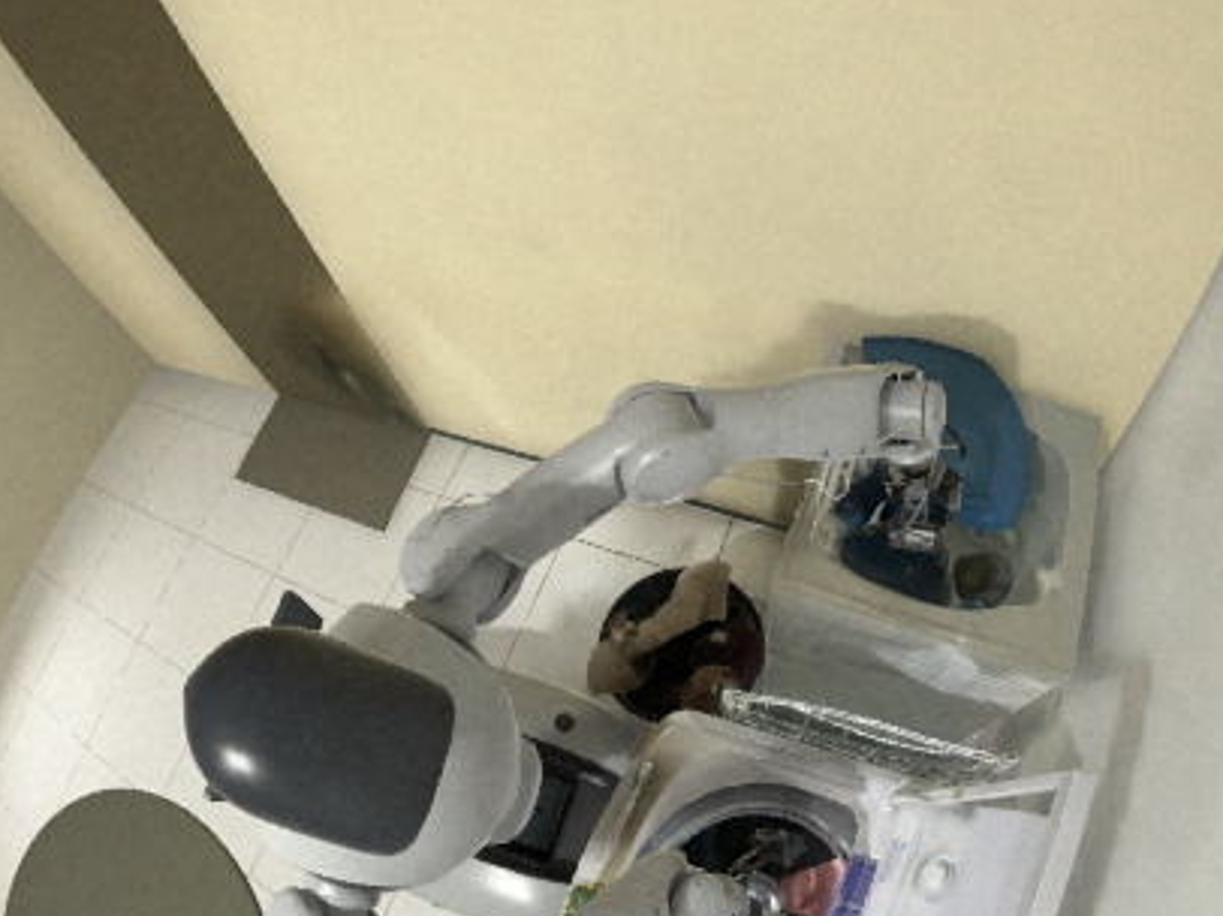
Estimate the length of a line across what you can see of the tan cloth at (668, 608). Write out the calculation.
True size ≈ 28.0 cm
Edges: (611, 632), (728, 583)
Size in pixels = √((728 - 611)² + (632 - 583)²) = 127 px
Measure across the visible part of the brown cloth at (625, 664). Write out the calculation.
True size ≈ 14.1 cm
Edges: (587, 664), (650, 664)
Size in pixels = 650 - 587 = 63 px
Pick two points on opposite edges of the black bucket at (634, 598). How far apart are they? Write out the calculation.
True size ≈ 22.1 cm
Edges: (602, 624), (679, 566)
Size in pixels = √((679 - 602)² + (624 - 566)²) = 96 px
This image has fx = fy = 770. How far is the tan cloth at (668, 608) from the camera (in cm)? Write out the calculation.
Distance from the camera = focal length × true size / size in pixels = 770 × 28.0 / 127 = 169.8 cm
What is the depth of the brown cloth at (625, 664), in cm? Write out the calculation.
Distance from the camera = focal length × true size / size in pixels = 770 × 14.1 / 63 = 172.3 cm
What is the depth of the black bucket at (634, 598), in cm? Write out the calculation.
Distance from the camera = focal length × true size / size in pixels = 770 × 22.1 / 96 = 177.3 cm
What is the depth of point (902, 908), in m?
0.882
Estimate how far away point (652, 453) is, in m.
0.762
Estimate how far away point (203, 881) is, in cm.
157.6
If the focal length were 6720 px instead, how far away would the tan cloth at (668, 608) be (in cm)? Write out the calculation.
Distance from the camera = focal length × true size / size in pixels = 6720 × 28.0 / 127 = 1481.6 cm
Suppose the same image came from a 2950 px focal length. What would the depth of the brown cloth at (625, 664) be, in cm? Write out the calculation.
Distance from the camera = focal length × true size / size in pixels = 2950 × 14.1 / 63 = 660.2 cm
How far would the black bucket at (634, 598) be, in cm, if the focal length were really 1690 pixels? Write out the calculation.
Distance from the camera = focal length × true size / size in pixels = 1690 × 22.1 / 96 = 389.1 cm
